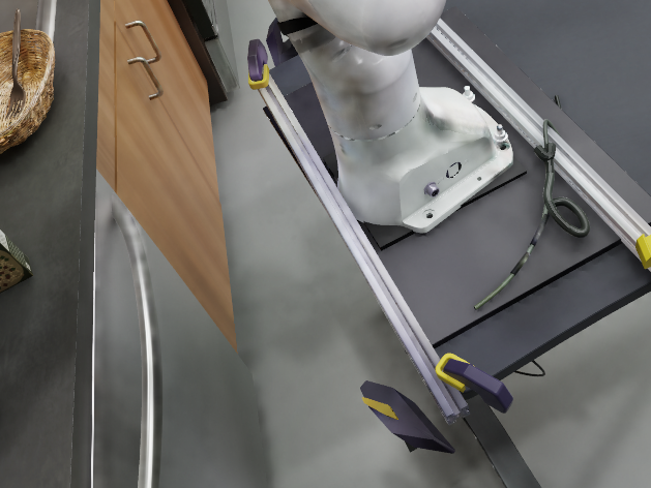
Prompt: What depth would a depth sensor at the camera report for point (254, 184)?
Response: It's 2.08 m away.

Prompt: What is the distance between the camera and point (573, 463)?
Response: About 1.49 m from the camera.

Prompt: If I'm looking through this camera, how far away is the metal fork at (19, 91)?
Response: Roughly 1.10 m from the viewpoint.

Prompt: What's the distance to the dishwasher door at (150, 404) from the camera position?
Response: It's roughly 0.88 m from the lens.

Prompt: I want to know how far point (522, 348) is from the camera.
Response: The camera is 0.82 m from point (522, 348).

